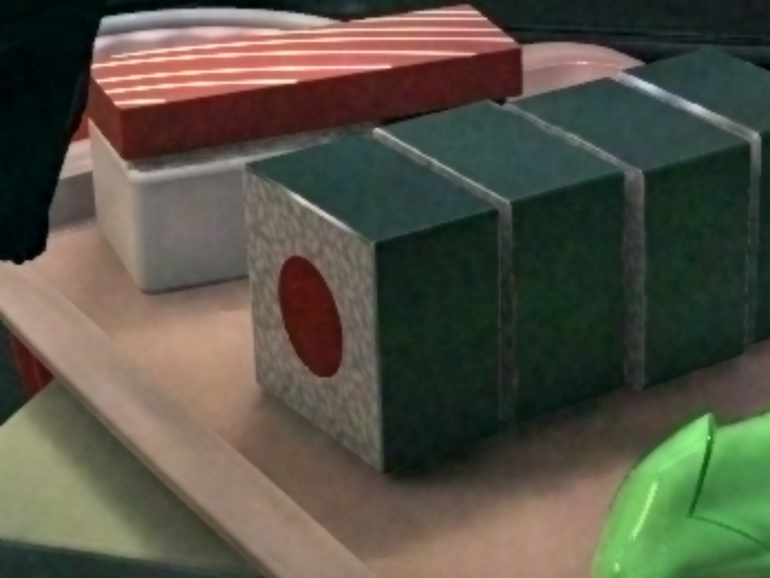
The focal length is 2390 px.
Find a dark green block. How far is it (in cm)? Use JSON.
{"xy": [396, 245], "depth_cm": 33.2}
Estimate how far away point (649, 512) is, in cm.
31.1
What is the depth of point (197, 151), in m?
0.404
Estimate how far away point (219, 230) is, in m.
0.402
